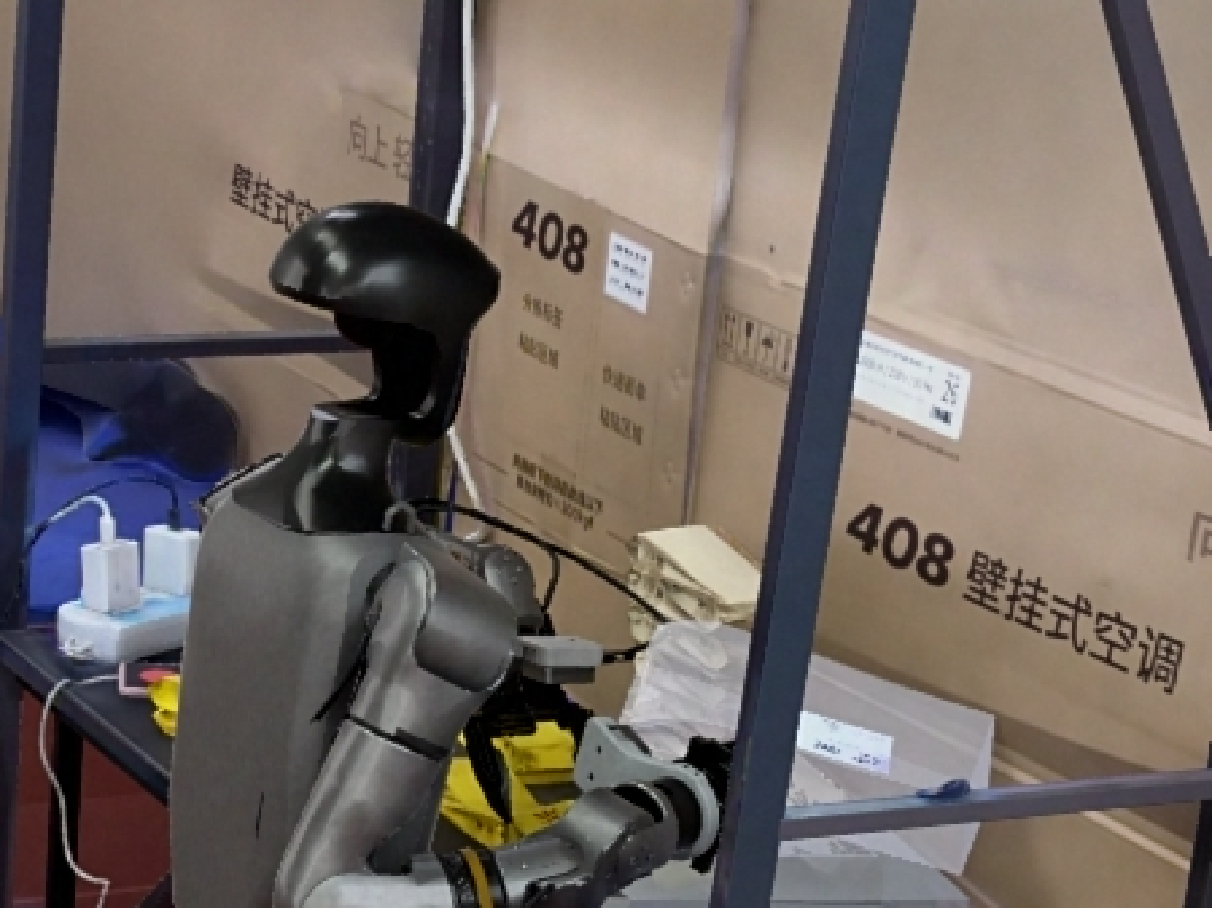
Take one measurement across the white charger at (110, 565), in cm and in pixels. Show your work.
Actual size ~ 8.0 cm
Edge pixels: (110, 515), (110, 613)
Size in the image = 613 - 515 = 98 px
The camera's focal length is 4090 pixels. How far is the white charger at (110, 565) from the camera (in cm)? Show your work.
Distance = focal length * actual size / size in the image = 4090 * 8.0 / 98 = 333.9 cm
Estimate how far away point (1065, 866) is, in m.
2.771
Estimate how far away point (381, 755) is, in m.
2.486
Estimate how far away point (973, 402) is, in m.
2.813
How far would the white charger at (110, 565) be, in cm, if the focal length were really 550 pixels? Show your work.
Distance = focal length * actual size / size in the image = 550 * 8.0 / 98 = 44.9 cm
